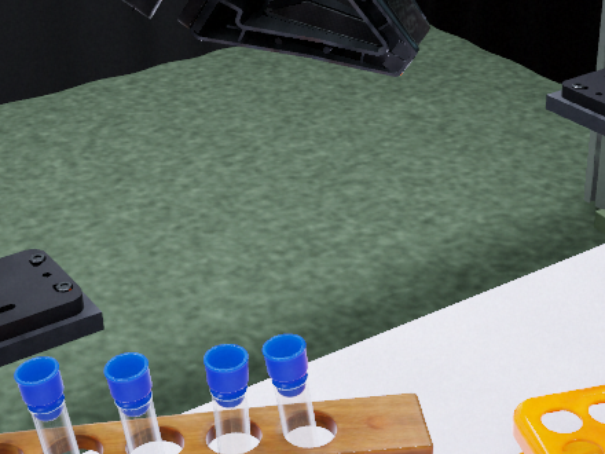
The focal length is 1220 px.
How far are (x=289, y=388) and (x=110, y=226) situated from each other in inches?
60.71

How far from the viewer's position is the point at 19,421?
1533 mm

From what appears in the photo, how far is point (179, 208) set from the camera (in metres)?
2.01

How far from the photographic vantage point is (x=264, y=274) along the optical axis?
182.1 cm

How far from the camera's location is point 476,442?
589 millimetres

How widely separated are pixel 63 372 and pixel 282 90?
96.5 cm

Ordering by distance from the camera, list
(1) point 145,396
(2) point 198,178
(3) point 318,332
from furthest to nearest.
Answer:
1. (2) point 198,178
2. (3) point 318,332
3. (1) point 145,396

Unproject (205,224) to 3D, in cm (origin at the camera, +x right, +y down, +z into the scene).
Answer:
(-15.5, -0.3, 195.6)

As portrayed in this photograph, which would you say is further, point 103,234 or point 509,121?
point 509,121

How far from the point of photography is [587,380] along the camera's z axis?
0.63 m

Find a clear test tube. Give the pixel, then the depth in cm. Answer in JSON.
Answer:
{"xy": [136, 431], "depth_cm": 44.7}

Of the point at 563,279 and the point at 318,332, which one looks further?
the point at 318,332

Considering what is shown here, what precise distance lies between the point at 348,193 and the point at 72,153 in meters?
0.52

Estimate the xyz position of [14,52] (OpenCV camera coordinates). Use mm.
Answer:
(-558, -337, 2361)

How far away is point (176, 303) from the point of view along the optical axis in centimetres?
175.9

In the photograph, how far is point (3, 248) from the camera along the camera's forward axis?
6.258 feet

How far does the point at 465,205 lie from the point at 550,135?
0.32 metres

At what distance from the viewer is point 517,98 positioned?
235.8 cm
